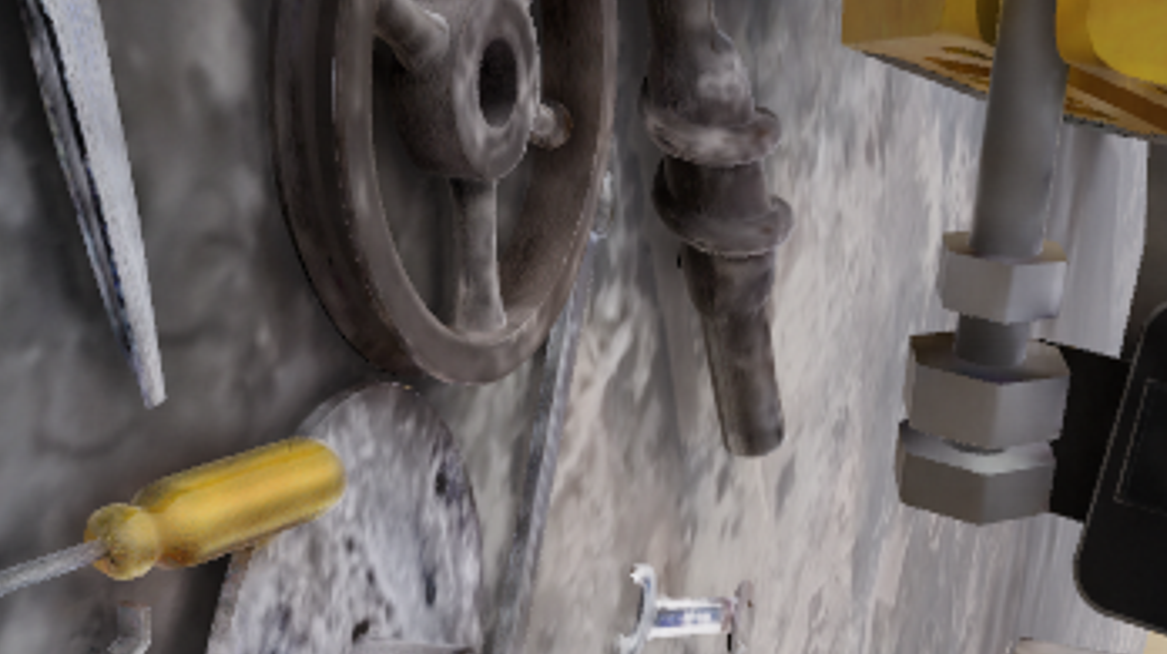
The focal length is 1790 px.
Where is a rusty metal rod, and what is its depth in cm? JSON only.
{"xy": [729, 202], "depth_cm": 58.3}
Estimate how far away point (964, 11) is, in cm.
14.0
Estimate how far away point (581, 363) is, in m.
0.565
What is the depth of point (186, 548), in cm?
34.6
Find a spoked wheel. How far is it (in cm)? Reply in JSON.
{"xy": [457, 112], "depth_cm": 42.1}
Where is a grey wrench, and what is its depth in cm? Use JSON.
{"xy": [561, 360], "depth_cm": 53.4}
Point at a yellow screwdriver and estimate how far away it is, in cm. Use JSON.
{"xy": [179, 538], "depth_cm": 34.5}
